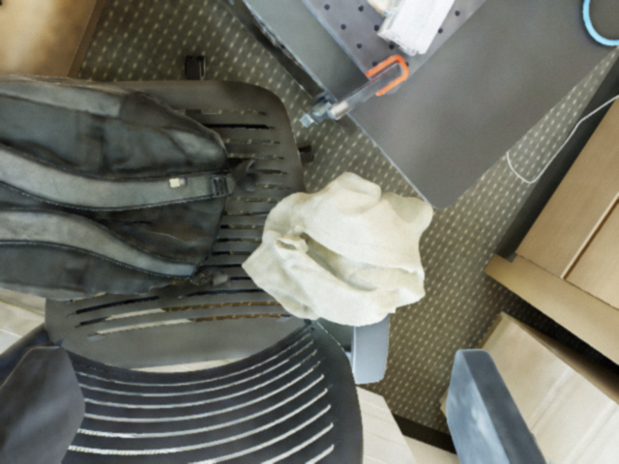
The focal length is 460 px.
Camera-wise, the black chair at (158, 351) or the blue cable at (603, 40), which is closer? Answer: blue cable
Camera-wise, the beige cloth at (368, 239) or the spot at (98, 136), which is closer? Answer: beige cloth at (368, 239)
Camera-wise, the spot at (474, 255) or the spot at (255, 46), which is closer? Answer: spot at (255, 46)
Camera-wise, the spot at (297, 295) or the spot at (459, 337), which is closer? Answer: spot at (297, 295)
